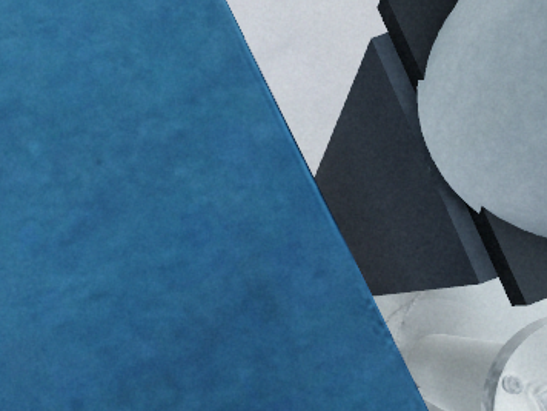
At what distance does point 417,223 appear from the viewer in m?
0.277

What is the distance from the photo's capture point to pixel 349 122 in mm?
334

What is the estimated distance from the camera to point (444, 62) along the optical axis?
0.222 meters

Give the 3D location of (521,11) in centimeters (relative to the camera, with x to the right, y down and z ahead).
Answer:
(8.6, -6.6, 17.2)

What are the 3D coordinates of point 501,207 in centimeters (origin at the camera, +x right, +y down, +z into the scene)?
(10.3, 0.3, 21.5)

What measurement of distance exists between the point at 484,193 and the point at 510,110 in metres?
0.046

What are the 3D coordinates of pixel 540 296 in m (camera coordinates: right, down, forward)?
(0.122, 0.044, 0.213)

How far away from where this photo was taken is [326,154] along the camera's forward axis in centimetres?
42.5

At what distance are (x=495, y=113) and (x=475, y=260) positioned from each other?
76 mm

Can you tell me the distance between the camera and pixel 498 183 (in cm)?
20.7

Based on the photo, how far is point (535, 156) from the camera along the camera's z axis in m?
0.185

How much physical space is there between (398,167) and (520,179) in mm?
84

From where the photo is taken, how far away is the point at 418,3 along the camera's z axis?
24.5 centimetres

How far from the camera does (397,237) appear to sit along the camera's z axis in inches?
12.54

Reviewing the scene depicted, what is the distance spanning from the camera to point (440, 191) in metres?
0.237

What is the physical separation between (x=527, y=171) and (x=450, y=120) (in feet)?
0.134
